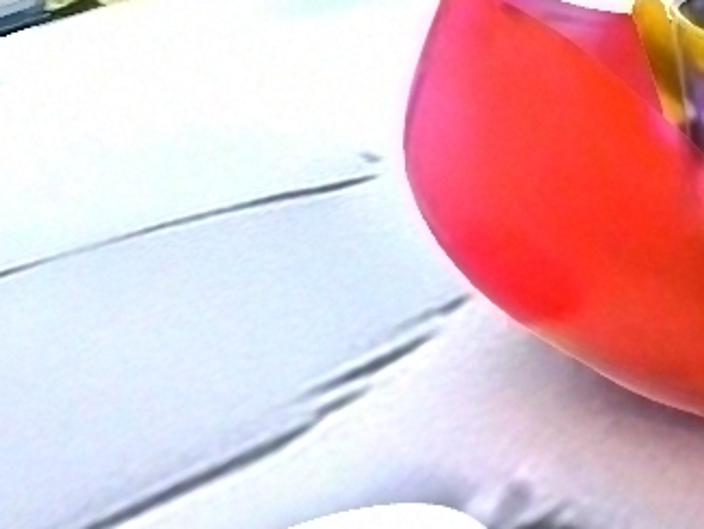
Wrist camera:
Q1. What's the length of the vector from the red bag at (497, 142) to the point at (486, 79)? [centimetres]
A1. 2.1 cm

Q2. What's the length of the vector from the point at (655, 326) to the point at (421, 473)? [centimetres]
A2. 7.9 cm

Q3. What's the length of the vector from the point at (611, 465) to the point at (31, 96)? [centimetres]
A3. 59.6 cm

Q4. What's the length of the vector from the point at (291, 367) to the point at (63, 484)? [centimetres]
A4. 8.8 cm

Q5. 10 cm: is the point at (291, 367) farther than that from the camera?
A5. yes

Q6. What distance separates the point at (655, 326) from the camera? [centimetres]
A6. 17.1 cm

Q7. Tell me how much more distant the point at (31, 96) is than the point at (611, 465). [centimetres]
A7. 40.9 cm

